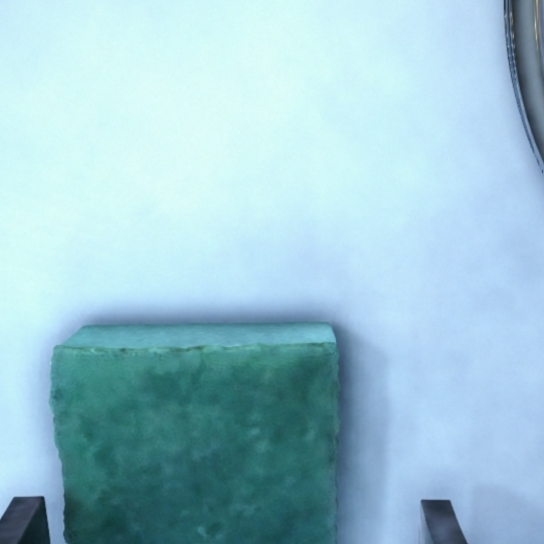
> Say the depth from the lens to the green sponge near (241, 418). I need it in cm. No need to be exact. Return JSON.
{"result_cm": 14}
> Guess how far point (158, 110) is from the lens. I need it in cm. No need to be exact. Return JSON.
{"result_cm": 14}
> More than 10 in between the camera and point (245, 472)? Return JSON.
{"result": false}
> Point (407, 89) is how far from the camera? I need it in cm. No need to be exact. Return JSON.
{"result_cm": 14}
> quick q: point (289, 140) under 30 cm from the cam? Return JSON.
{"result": true}
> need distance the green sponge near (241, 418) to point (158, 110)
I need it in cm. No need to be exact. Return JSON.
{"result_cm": 7}
